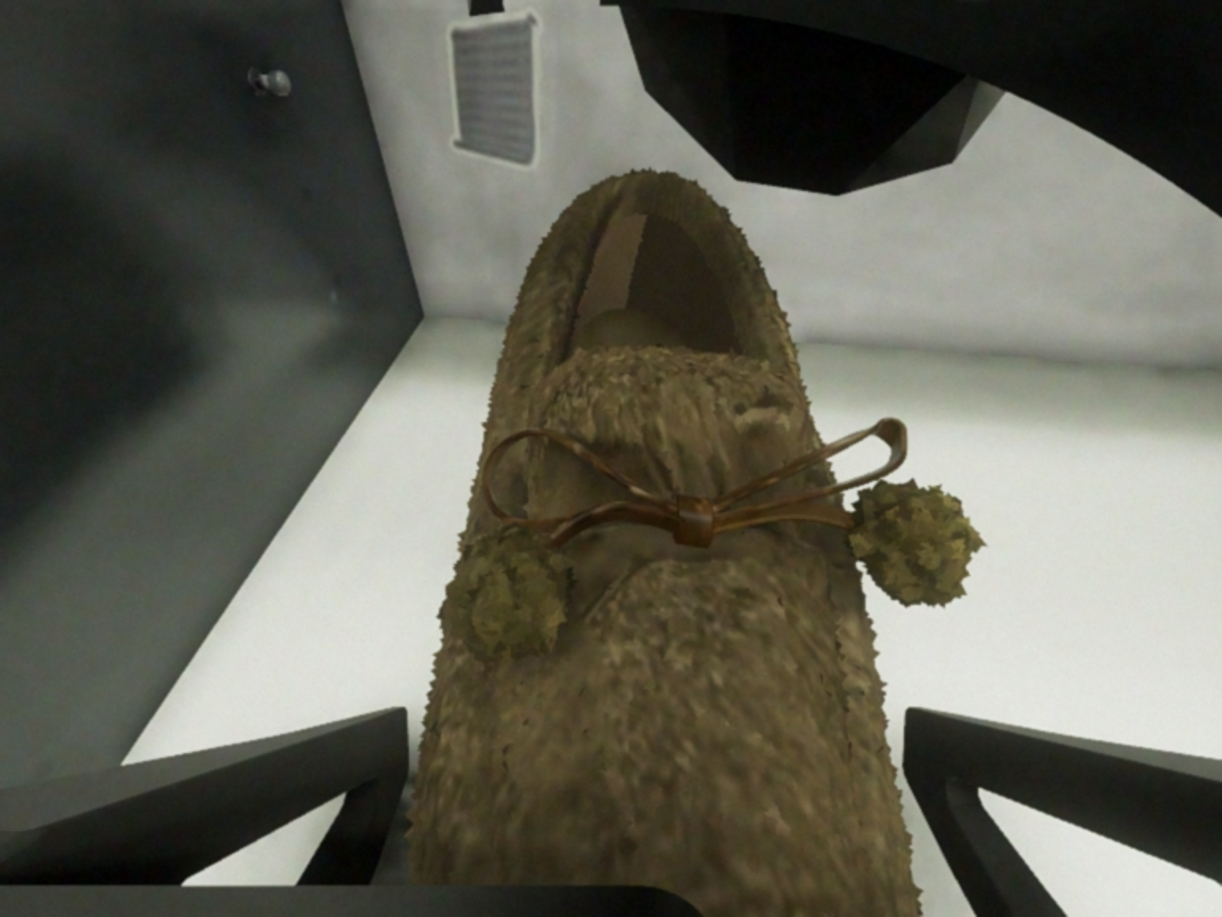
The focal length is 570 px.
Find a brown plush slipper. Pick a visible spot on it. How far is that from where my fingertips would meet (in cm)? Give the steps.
Where the fingertips would meet: pixel (655, 738), depth ≈ 11.5 cm
Brown plush slipper: pixel (659, 546), depth ≈ 9.9 cm
Ahead = object depth − fingertip depth = 9.9 − 11.5 = -1.6 cm
Right of the fingertips ≈ -0.1 cm
Down from the fingertips ≈ -4.1 cm
Straight-line distance = √(ahead² + right² + down²) = √((-1.6)² + (-0.1)² + (-4.1)²) = 4.4 cm
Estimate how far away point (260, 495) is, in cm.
17.5
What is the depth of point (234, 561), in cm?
16.7
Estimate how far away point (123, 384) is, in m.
0.13
